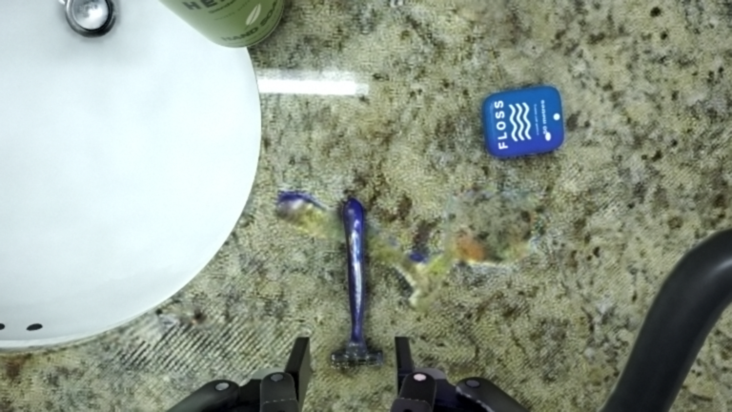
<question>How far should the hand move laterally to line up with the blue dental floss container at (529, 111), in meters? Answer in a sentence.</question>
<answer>The lateral shift required before the jaws line up with the blue dental floss container at (529, 111) is 0.117 m right.</answer>
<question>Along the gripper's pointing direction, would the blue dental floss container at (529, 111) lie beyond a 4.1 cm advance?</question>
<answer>yes</answer>
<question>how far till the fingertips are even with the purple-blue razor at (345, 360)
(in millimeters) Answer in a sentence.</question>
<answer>The approach-axis offset between the TCP and the purple-blue razor at (345, 360) is 102 mm.</answer>
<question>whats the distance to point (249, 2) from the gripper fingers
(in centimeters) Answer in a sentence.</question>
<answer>The straight-line distance between the gripper tips and point (249, 2) is 19.5 cm.</answer>
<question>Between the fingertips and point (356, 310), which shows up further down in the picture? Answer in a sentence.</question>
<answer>In the picture, the fingertips appear further down.</answer>
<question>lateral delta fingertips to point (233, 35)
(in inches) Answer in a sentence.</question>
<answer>Laterally, point (233, 35) lies away from the gripper tips by 3.0 in left.</answer>
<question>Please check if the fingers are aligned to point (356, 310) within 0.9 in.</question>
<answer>yes</answer>
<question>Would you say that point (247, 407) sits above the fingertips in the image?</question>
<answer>No.</answer>
